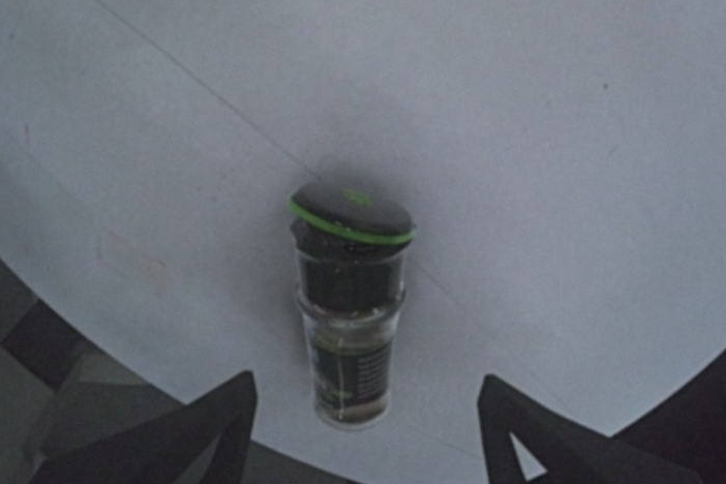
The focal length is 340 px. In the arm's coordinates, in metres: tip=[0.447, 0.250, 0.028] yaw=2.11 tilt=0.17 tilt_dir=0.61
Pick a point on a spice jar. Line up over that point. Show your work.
Spice jar: pixel (337, 236)
Spot straight below the gripper: (367, 354)
Offset right in the picture ≈ -0.010 m
Offset up in the picture ≈ 0.046 m
Picture right, in the arm's axes = (cos(yaw), sin(yaw)) = (cos(2.11), sin(2.11)) = (-0.513, 0.858)
Picture up, in the arm's axes = (-sin(yaw), cos(yaw)) = (-0.858, -0.513)
Move = offset right × picture right + offset up × picture up = -0.010 × (-0.513, 0.858) + 0.046 × (-0.858, -0.513) = (-0.034, -0.032) m
Target = tip + move = (0.447, 0.250) + (-0.034, -0.032) = (0.413, 0.218) m
Distance to move = √((-0.034)² + (-0.032)²) = 0.047 m
Lined up already (within 0.02 m)? 0.047 ≥ 0.02, so no
